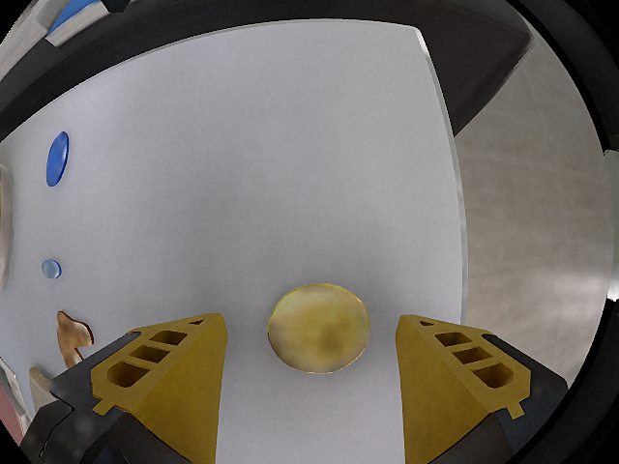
**Tell me the horizontal and vertical moves to align the end effector with the surface at (64, 139). I need it in mm.**
182 millimeters left / 87 millimeters up

**Tell me the horizontal and vertical moves to align the end effector with the surface at (47, 159). I need it in mm.**
204 millimeters left / 76 millimeters up

**In a straight line, how far is the yellow disc at (316, 315) from the fingertips (mm)?**
11 millimeters

